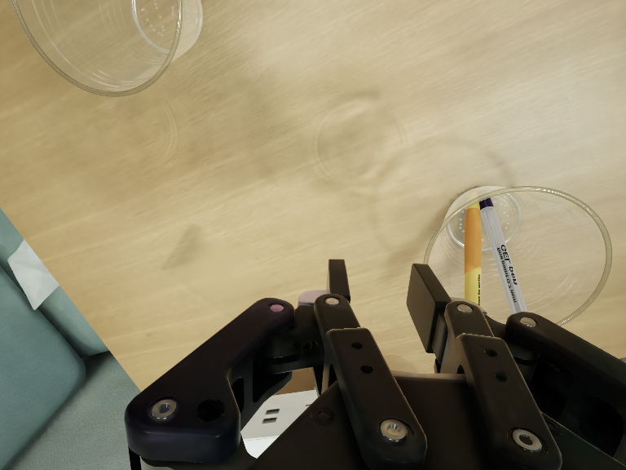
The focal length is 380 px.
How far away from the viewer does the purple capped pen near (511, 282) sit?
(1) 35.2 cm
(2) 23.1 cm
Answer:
(2)
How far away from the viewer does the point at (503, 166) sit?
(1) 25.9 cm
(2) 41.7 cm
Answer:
(1)
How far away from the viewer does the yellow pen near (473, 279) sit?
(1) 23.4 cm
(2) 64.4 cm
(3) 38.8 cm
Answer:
(1)
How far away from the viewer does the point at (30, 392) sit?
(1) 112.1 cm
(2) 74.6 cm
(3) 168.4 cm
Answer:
(2)
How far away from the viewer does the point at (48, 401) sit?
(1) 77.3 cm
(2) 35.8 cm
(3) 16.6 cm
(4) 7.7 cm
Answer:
(1)
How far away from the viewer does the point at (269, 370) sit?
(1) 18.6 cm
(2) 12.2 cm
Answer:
(2)
